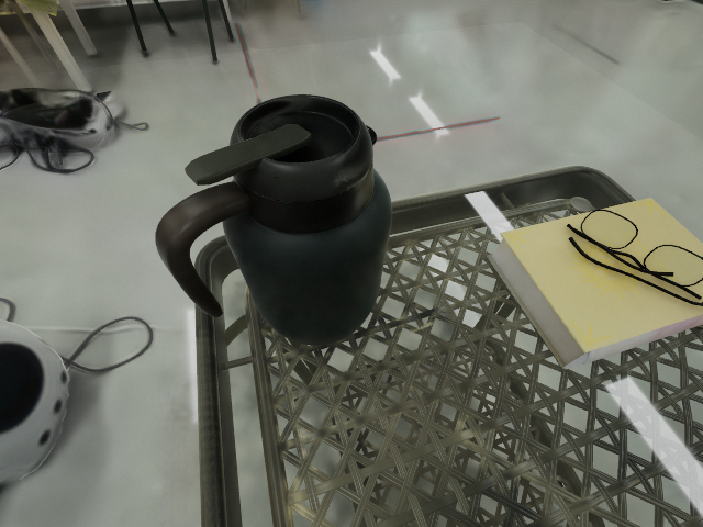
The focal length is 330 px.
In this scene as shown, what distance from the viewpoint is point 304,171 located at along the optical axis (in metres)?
0.20

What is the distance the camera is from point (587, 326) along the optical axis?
332 mm

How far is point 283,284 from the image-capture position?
0.25 metres

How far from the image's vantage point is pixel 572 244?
0.37 metres

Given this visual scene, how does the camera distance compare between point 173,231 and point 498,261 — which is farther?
point 498,261

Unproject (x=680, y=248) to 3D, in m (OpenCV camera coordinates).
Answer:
(0.338, -0.015, 0.342)

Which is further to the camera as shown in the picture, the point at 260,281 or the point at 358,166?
the point at 260,281

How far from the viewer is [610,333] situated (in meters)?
0.33

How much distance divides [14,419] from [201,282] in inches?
33.01

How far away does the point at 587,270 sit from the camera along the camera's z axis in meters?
0.37

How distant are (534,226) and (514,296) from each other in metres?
0.09

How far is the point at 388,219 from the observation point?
25.9 cm

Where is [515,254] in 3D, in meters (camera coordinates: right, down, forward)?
(0.188, -0.011, 0.382)

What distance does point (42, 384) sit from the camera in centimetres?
78.0

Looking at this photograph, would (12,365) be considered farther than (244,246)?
Yes

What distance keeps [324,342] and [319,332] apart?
0.03 metres
